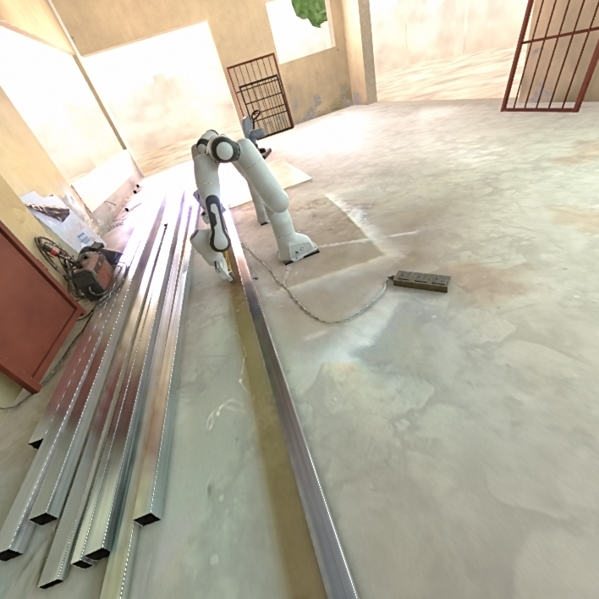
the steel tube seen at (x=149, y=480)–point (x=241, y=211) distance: 2.11 meters
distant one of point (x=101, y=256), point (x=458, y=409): point (x=101, y=256)
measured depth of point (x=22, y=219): 1.65 meters
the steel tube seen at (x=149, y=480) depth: 0.80 meters
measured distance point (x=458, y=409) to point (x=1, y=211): 2.26 meters
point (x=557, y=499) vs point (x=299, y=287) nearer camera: point (x=557, y=499)
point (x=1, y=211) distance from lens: 1.52 meters
